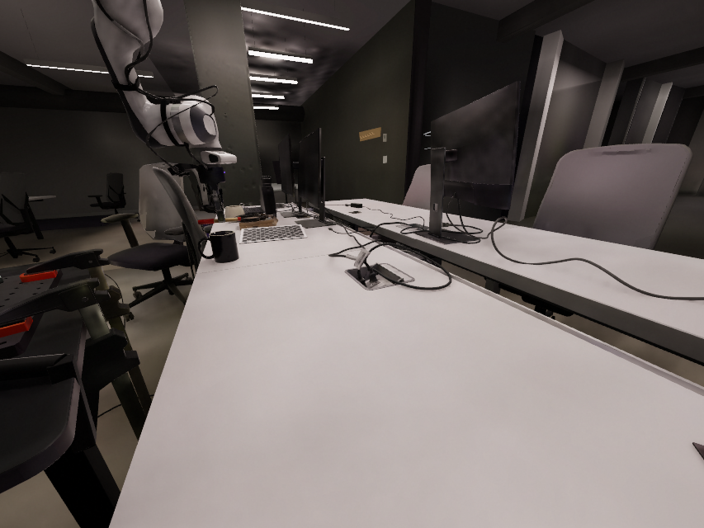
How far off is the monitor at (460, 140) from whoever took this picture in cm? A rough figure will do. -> 98
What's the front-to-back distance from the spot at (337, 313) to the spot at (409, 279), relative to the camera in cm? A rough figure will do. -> 17
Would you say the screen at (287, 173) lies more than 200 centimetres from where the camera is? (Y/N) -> N
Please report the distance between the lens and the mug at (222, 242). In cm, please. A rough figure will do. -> 84
